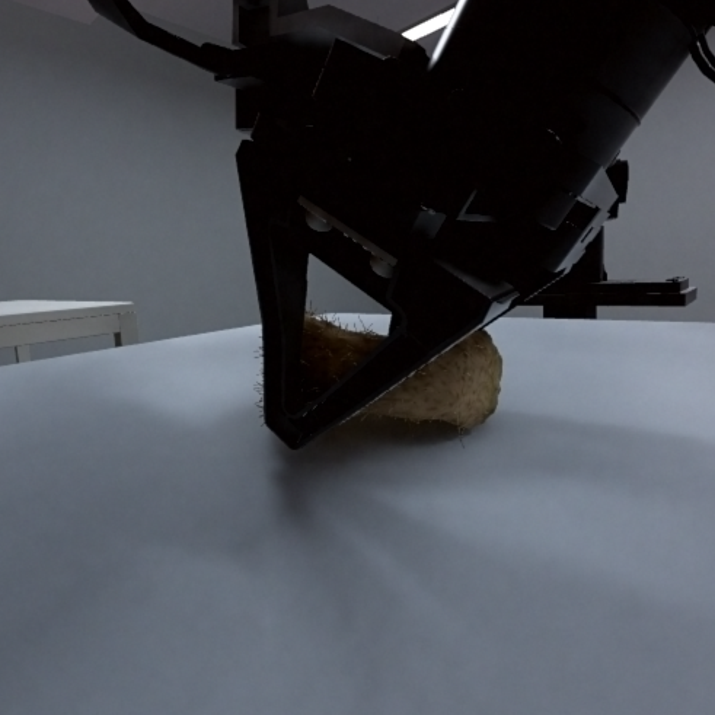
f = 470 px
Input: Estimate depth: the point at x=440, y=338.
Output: 105 millimetres
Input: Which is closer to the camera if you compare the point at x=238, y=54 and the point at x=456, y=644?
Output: the point at x=456, y=644
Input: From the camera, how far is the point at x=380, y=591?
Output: 86 millimetres
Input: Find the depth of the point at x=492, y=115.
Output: 89 millimetres
